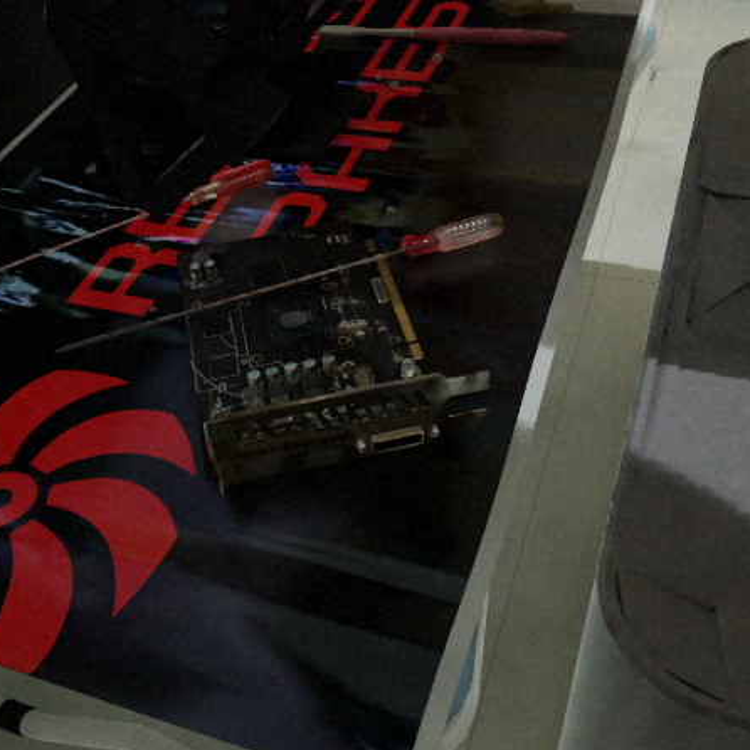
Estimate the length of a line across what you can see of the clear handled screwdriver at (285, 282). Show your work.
Real size: about 24.5 cm
Opposite edges: (59, 348), (502, 221)
Size in the image = sqrt((502 - 59)^2 + (348 - 221)^2) = 461 px
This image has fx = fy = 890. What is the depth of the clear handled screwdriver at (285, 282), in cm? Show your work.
Distance from the camera = focal length * real size / size in the image = 890 * 24.5 / 461 = 47.3 cm
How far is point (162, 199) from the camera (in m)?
0.294
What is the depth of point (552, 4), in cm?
67.9
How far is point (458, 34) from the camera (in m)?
0.642
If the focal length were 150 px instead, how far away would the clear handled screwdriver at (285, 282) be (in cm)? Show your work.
Distance from the camera = focal length * real size / size in the image = 150 * 24.5 / 461 = 8.0 cm
